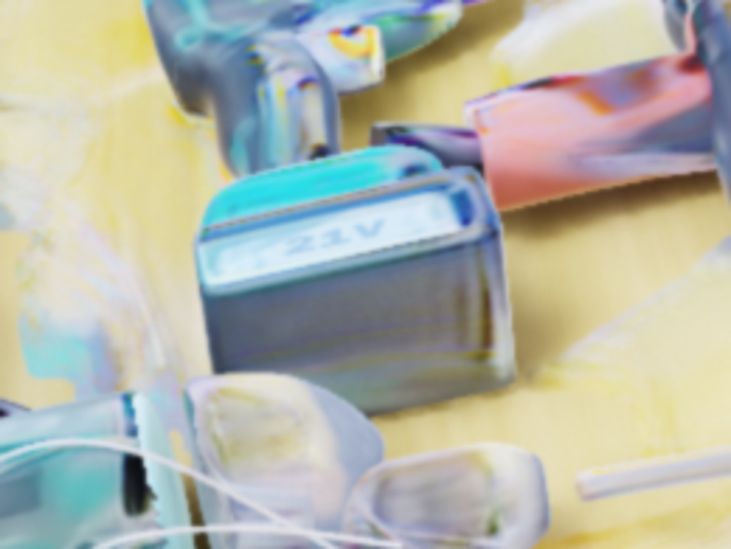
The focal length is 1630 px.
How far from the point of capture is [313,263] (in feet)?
1.690

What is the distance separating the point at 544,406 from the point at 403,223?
0.285 feet

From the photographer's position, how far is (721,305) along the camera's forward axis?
569mm

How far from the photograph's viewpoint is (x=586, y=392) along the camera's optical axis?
0.556m

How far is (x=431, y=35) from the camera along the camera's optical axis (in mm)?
661

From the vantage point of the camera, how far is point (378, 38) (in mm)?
631

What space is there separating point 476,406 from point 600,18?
20.0 cm

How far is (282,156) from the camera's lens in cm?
59.0

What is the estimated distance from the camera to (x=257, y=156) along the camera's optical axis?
596 millimetres

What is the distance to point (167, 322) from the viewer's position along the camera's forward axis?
610 millimetres

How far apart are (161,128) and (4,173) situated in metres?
0.066

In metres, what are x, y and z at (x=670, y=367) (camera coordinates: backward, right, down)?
(-0.556, 0.104, 0.032)

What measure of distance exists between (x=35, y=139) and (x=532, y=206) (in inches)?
8.49

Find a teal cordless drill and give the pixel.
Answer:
(366, 282)

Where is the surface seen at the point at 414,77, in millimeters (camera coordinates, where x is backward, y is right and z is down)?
(-672, 20, -81)
